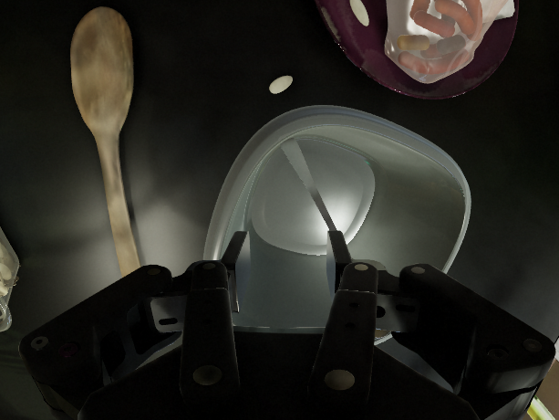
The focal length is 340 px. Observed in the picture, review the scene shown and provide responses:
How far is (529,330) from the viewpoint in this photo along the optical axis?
67mm

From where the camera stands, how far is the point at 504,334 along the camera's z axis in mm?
68

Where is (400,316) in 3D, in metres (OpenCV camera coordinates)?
(0.040, 0.036, 0.105)

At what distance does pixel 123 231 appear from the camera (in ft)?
0.82

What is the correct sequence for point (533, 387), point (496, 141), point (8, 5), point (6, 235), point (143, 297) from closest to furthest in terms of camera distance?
1. point (533, 387)
2. point (143, 297)
3. point (8, 5)
4. point (6, 235)
5. point (496, 141)

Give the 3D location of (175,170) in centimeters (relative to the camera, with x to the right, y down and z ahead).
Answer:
(-7.8, -2.9, 24.8)

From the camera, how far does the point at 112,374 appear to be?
0.285 ft

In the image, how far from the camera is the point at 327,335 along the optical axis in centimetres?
7.2

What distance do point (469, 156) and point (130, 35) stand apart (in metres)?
0.30

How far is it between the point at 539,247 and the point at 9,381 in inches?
28.64

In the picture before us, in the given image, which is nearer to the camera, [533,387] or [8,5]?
[533,387]

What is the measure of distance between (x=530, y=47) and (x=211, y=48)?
11.79 inches

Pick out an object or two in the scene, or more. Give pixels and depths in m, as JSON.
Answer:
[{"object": "wooden spoon", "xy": [97, 60], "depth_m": 0.200}, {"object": "steel teaspoon", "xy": [302, 171], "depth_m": 0.243}]

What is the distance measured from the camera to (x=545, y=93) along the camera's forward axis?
26.7 cm

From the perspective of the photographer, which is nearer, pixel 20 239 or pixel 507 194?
pixel 20 239

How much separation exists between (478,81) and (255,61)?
0.581ft

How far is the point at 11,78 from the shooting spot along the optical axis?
0.638 ft

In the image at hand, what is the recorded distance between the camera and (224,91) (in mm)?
230
